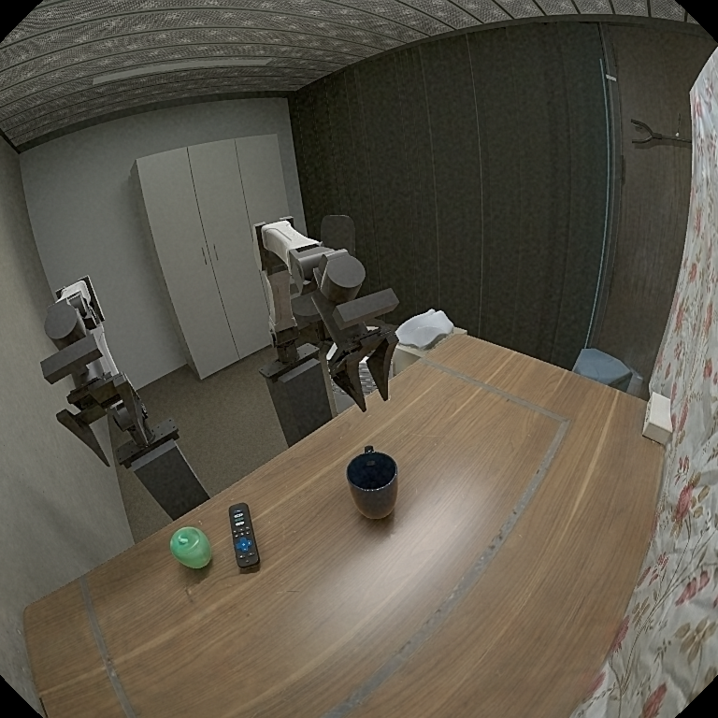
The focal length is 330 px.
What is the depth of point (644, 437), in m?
0.56
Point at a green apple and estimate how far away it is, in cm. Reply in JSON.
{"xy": [193, 549], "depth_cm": 42.9}
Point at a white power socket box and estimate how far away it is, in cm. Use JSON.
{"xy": [658, 420], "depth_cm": 53.5}
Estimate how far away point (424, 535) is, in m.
0.50
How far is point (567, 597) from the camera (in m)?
0.34
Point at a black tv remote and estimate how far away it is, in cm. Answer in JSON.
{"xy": [245, 532], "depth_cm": 50.9}
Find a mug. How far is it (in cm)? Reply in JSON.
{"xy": [373, 480], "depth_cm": 57.9}
